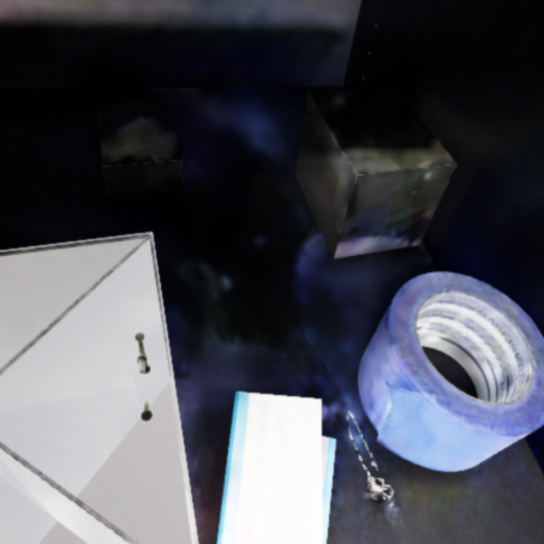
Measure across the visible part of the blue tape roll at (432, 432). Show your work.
True size ~ 13.0 cm
Edge pixels: (416, 463), (505, 294)
Apparent size = sqrt((505 - 416)**2 + (463 - 294)**2) = 191 px
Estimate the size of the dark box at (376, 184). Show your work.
True size ~ 15.4 cm
Edge pixels: (371, 87), (380, 250)
Apparent size = sqrt((380 - 371)**2 + (250 - 87)**2) = 163 px
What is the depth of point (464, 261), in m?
0.408
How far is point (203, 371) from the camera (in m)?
0.354
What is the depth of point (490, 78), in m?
0.357
